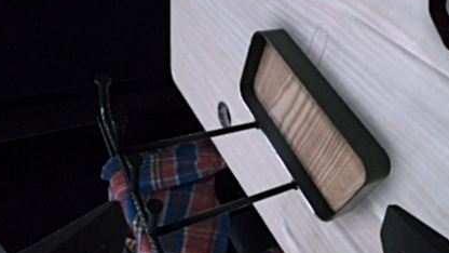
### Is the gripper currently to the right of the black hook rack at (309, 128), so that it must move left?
no

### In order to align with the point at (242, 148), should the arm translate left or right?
left

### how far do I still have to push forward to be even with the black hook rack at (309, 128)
22.7 cm

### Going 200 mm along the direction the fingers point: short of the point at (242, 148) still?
yes

